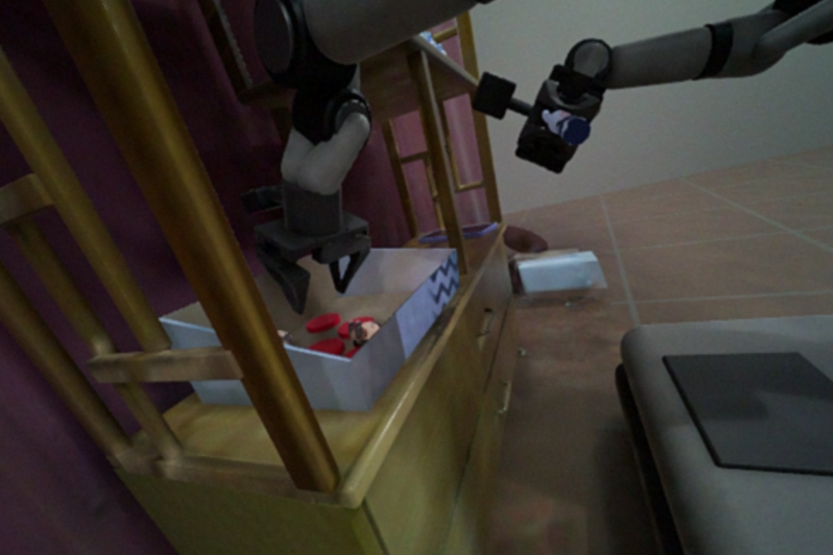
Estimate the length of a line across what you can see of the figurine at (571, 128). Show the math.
Physical size ≈ 5.0 cm
Opposite edges: (542, 118), (588, 135)
Size in pixels = √((588 - 542)² + (135 - 118)²) = 49 px
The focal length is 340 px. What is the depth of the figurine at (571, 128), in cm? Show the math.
Distance from the camera = focal length · physical size / size in pixels = 340 · 5.0 / 49 = 34.7 cm
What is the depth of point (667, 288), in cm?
111.9
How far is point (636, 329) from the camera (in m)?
0.59
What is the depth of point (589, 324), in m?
1.03
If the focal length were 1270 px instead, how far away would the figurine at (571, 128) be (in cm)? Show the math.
Distance from the camera = focal length · physical size / size in pixels = 1270 · 5.0 / 49 = 129.6 cm
